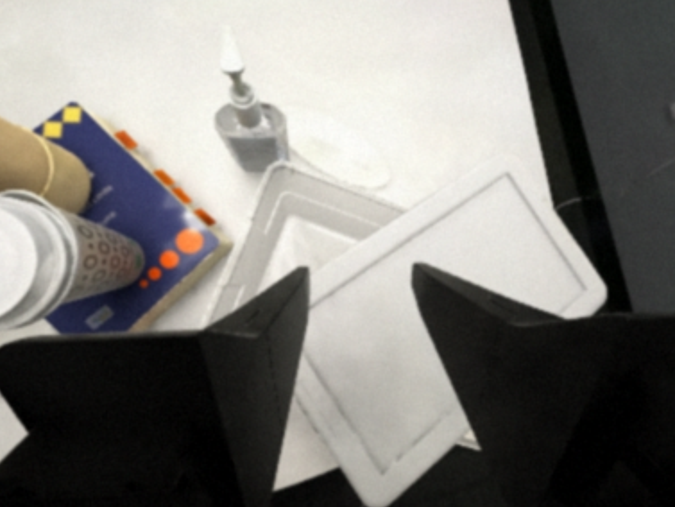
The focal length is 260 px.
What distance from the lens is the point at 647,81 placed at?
3.235ft

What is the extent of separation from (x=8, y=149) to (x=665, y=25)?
179.7cm

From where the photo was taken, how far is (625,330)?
1.43 inches

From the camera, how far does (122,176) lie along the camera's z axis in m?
0.305

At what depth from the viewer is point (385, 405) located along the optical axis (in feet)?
0.804

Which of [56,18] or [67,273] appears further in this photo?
[56,18]

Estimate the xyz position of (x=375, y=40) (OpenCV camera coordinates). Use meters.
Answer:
(0.062, -0.349, 0.412)

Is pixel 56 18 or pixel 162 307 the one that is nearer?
pixel 162 307

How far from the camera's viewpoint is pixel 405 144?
40.4 centimetres

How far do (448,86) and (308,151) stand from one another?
263 mm

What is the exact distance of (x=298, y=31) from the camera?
0.396 m

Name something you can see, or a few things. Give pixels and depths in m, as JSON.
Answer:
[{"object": "clear pump bottle", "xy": [242, 117], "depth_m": 0.249}, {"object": "lidded paper coffee cup", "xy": [101, 273], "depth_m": 0.224}, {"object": "oval card", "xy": [348, 154], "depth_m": 0.387}]

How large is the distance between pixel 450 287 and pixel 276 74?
1.424 feet

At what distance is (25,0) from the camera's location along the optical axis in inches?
13.75

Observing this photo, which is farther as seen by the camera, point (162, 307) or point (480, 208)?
point (162, 307)

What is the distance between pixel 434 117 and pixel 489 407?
45.0cm

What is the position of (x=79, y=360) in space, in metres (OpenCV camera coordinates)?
(-0.034, 0.014, 0.036)

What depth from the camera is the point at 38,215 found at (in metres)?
0.181
